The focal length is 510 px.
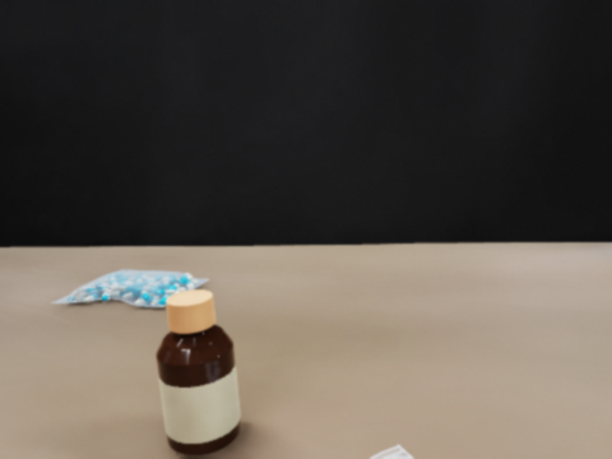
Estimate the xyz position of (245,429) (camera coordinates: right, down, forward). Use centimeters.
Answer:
(-3.7, 12.4, 32.0)

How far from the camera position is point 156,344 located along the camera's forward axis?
1.474 ft

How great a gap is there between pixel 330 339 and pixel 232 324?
0.101m

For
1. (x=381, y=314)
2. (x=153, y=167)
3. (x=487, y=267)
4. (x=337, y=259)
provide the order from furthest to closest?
(x=153, y=167) > (x=337, y=259) > (x=487, y=267) > (x=381, y=314)

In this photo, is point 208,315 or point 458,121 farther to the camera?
point 458,121

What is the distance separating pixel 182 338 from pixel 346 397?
12.3 cm

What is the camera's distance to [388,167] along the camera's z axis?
0.707 m

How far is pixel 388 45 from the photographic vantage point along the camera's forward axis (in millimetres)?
673

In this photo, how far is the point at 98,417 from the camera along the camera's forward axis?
345mm

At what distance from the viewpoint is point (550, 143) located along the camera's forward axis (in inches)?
25.68

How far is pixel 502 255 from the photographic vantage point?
64.2 cm

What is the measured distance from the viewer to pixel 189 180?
0.764 m

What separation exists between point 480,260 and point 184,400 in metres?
0.446

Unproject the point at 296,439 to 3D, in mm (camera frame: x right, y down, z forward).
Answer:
(-6, 125, 306)

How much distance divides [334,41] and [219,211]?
11.39 inches

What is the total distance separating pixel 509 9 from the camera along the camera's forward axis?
63.1cm

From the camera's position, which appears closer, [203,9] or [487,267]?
[487,267]

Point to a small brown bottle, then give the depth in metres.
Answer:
(202, 385), 0.287 metres
